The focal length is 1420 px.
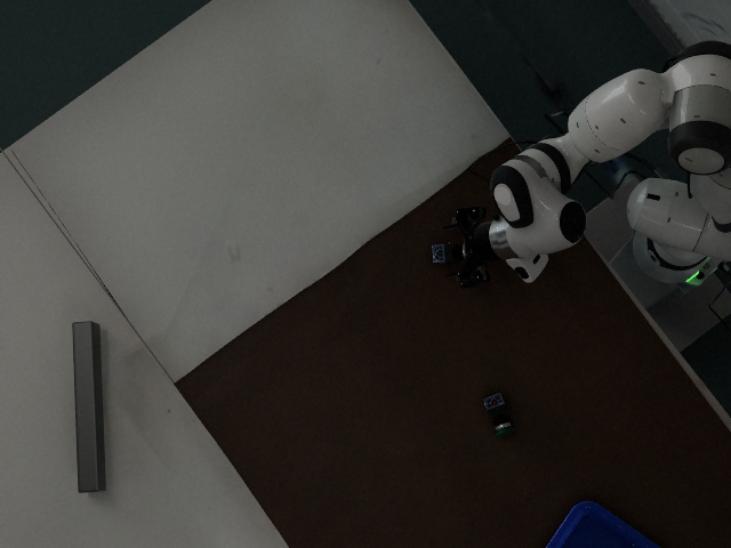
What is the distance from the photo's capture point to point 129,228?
2756mm

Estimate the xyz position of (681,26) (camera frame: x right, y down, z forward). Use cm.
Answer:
(74.9, -58.6, 336.3)

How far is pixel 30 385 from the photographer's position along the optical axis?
8.948 ft

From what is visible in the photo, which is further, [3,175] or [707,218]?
[3,175]

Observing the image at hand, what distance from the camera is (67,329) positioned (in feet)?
8.980

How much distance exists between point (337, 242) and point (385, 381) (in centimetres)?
28.4

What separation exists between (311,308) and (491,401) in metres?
0.386

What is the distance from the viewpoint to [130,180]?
276.8 cm

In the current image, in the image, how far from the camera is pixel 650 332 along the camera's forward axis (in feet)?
8.776

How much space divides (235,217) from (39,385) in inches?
19.54

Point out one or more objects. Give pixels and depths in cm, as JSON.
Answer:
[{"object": "gray bar", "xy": [83, 425], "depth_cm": 265.2}, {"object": "green button", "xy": [497, 405], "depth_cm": 264.6}]

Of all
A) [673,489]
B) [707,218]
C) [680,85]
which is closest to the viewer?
[680,85]

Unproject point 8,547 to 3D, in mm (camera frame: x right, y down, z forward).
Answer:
(-677, 519, 2690)

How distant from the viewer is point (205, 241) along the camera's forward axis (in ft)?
9.004

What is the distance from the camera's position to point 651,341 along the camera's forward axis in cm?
267.3

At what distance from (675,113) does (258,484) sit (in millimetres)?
1070

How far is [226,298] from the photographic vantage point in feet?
8.950

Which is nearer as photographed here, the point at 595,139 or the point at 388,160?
the point at 595,139
